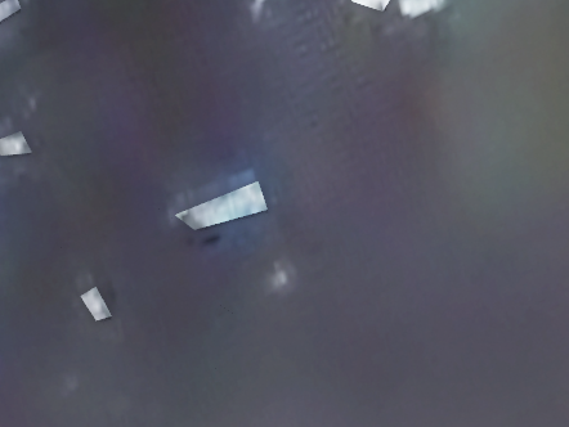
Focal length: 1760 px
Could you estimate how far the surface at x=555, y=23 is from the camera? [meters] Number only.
1.30
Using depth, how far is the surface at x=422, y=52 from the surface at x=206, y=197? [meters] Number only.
0.20
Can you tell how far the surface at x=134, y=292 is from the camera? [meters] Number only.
1.24
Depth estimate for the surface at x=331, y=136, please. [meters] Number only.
1.28
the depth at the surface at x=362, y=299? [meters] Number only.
1.19
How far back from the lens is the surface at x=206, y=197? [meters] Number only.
1.27
